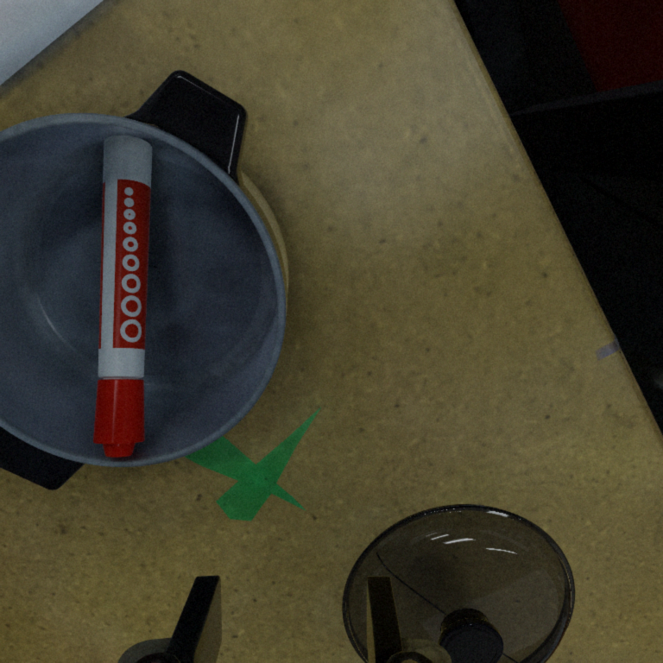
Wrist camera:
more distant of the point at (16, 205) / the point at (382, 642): point at (16, 205)
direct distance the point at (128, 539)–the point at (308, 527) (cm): 9.4
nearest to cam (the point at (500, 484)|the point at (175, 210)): point at (175, 210)
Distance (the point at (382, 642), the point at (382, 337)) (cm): 14.5
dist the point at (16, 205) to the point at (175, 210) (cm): 6.2
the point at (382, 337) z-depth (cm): 26.6
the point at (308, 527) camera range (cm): 29.6
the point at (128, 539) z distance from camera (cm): 29.7
